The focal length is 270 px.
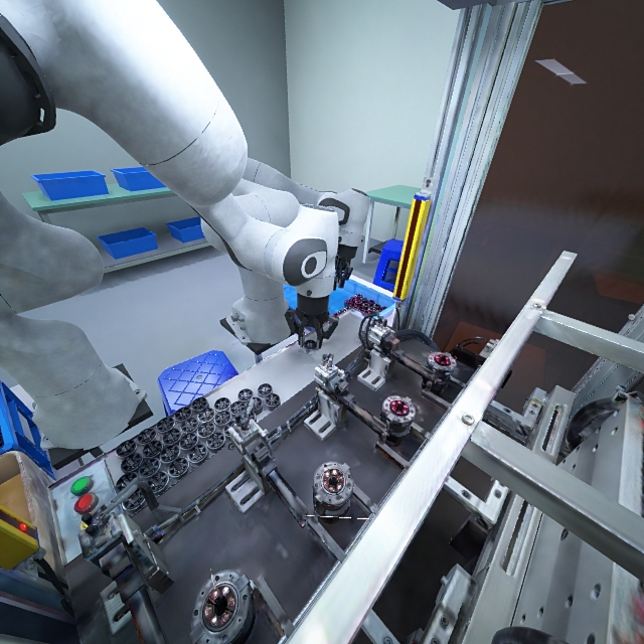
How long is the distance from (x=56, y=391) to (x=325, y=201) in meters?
0.817

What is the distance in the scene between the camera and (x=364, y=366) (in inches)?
28.44

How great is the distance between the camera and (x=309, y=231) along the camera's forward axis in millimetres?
481

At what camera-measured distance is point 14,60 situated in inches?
6.64

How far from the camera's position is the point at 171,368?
47.33 inches

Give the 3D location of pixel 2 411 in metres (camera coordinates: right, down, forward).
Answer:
(-0.690, 0.192, 0.593)

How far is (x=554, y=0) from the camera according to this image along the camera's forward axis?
0.448 metres

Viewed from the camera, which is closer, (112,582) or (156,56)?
(156,56)

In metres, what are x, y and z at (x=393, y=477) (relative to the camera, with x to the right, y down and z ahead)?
(0.130, 0.282, 0.498)

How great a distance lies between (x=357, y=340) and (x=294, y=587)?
0.560 meters

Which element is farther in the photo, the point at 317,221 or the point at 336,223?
the point at 336,223

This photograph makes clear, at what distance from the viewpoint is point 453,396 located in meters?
0.649

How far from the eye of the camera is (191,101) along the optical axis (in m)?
0.234

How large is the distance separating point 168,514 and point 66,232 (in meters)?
0.466

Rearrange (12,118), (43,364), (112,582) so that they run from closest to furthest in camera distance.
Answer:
(12,118) → (112,582) → (43,364)

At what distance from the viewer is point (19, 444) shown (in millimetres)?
593

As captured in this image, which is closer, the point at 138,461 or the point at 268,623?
the point at 268,623

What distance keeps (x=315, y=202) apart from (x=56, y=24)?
0.885 m

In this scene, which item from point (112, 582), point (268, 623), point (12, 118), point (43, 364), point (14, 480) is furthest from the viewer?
point (14, 480)

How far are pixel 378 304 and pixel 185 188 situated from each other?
969mm

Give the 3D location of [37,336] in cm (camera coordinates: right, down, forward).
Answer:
(-44.2, 2.3, 42.7)

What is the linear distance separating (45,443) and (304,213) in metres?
0.662

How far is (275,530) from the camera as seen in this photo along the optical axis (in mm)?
429
